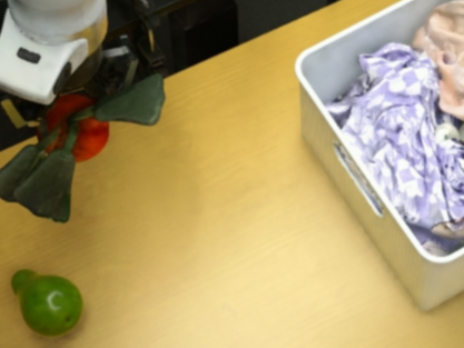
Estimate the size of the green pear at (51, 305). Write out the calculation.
Actual size ≈ 7.2 cm
Edge pixels: (17, 299), (82, 312)
Size in the image = √((82 - 17)² + (312 - 299)²) = 66 px
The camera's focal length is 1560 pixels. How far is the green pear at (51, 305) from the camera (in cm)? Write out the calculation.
Depth = focal length · actual size / size in the image = 1560 · 7.2 / 66 = 170.2 cm
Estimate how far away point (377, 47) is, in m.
1.786
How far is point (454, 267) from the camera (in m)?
1.648
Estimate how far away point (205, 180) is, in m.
1.810
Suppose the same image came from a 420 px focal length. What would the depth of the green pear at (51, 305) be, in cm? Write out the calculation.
Depth = focal length · actual size / size in the image = 420 · 7.2 / 66 = 45.8 cm
